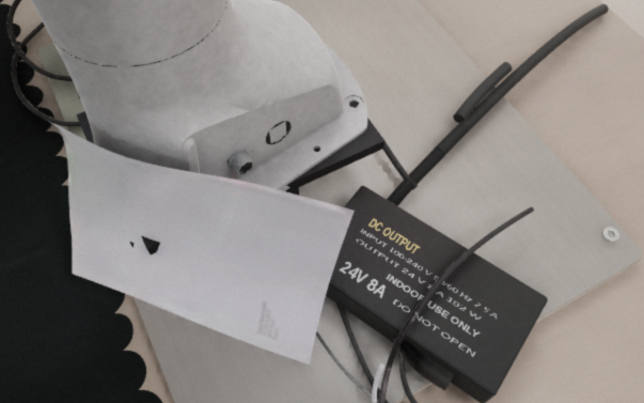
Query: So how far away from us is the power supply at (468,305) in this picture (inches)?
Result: 17 inches
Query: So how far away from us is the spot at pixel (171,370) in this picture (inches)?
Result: 17 inches
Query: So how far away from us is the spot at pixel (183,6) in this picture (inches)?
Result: 12 inches
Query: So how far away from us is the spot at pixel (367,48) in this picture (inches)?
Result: 24 inches
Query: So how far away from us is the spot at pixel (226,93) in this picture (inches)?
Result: 15 inches
